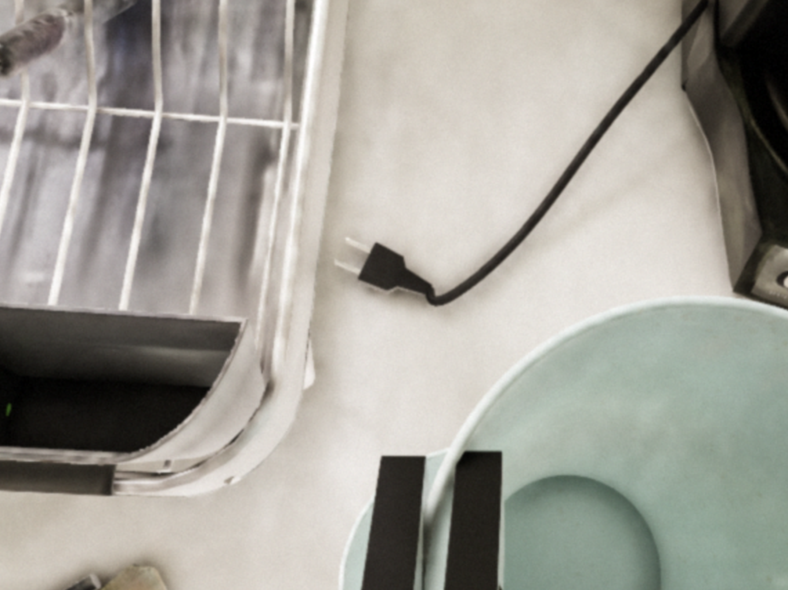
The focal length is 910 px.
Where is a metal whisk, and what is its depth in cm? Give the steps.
Pixel: (29, 44)
Endpoints: (20, 23), (40, 60)
Size in pixels = √((40 − 20)² + (60 − 23)²) = 42 px
Real size ≈ 1.7 cm
Distance = focal length × real size ÷ size in pixels = 910 × 1.7 ÷ 42 = 36.8 cm
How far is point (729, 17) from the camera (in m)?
0.461
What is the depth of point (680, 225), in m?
0.499
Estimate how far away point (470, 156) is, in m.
0.499
